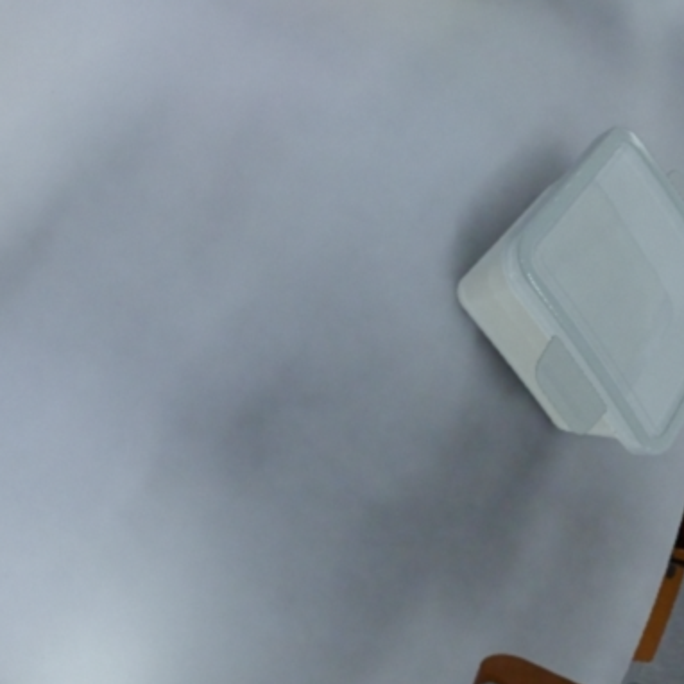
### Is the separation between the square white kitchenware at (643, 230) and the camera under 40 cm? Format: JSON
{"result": true}

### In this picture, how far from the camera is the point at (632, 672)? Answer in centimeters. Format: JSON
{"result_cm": 115.1}

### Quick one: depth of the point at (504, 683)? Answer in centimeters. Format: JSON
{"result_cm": 9.8}

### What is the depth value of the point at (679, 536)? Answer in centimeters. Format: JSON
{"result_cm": 77.4}

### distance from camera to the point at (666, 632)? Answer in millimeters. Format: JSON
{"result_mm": 1201}

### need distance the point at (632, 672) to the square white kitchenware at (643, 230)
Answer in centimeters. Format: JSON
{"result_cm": 152.5}

